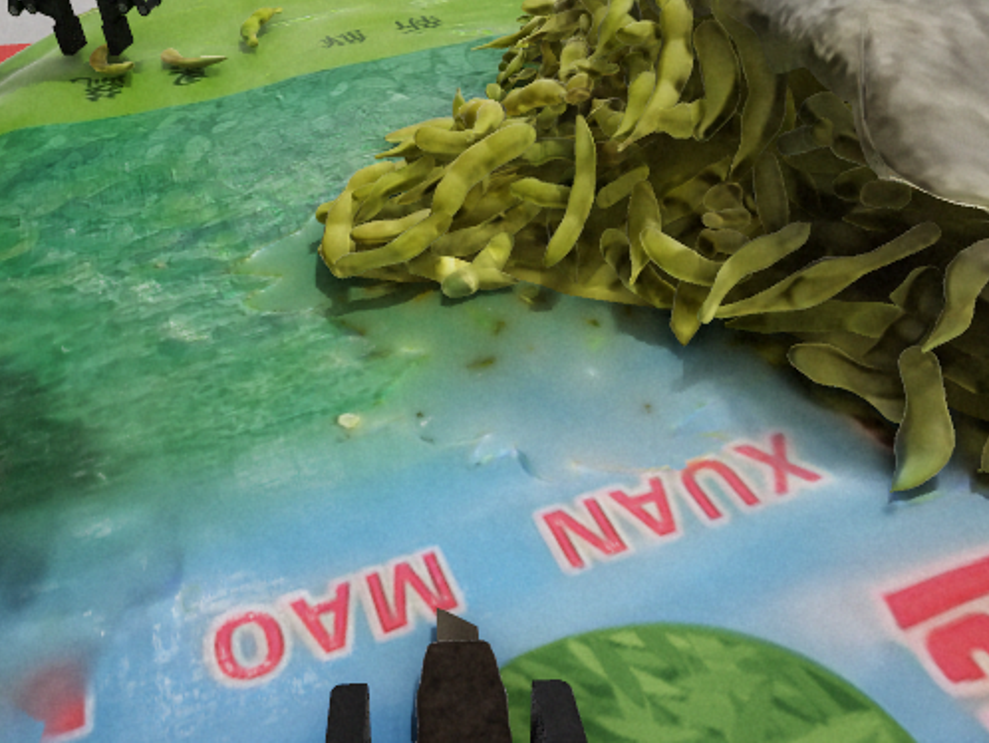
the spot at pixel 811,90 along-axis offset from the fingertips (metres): 0.15
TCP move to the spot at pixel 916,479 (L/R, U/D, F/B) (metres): right 0.13; up 0.03; forward 0.06
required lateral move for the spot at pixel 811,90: right
